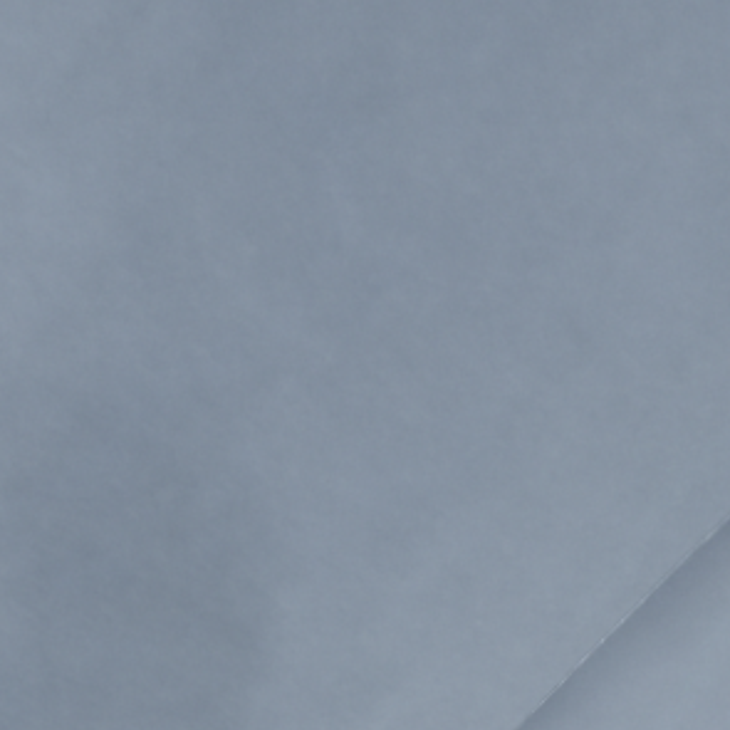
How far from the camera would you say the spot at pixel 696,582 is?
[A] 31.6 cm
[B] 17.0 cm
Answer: [B] 17.0 cm
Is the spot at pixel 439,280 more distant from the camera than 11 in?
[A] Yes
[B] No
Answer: [B] No
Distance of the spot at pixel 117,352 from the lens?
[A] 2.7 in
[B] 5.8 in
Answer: [B] 5.8 in
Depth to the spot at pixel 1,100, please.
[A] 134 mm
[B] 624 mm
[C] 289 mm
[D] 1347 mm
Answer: [A] 134 mm
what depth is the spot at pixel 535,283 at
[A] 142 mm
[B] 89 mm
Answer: [A] 142 mm
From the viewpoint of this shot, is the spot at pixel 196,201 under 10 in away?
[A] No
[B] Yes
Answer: [B] Yes
